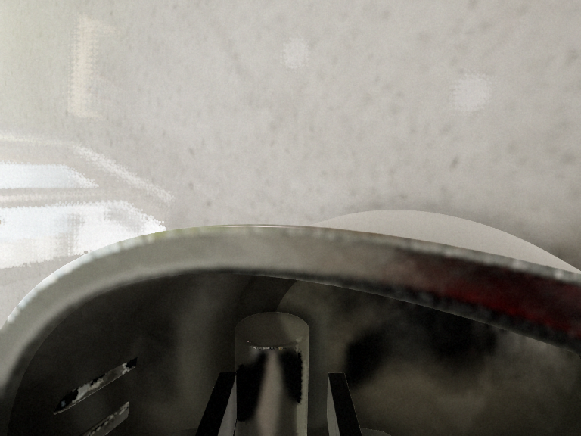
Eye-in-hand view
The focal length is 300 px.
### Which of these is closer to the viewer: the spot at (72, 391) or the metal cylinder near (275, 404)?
The spot at (72, 391).

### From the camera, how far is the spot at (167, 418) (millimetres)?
115 mm.

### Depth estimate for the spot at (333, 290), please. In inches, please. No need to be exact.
5 in.

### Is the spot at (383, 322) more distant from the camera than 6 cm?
Yes.

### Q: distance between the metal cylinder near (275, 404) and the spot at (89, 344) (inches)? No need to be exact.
3 in.

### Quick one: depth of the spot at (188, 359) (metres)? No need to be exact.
0.12 m.

